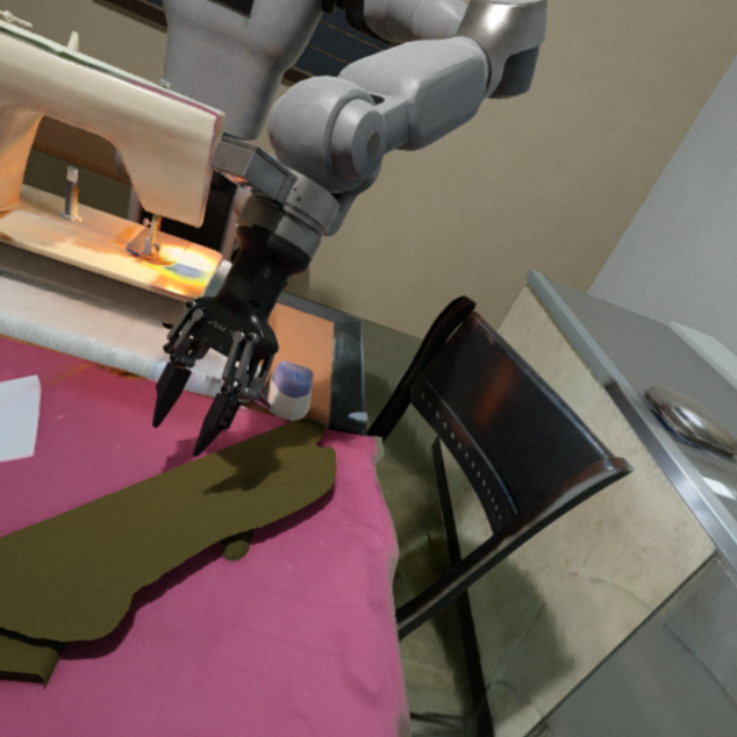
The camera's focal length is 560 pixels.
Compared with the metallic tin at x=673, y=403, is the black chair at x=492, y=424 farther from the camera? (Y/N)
N
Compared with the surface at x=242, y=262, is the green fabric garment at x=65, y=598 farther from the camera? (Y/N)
N
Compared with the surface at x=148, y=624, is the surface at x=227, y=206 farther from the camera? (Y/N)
Y
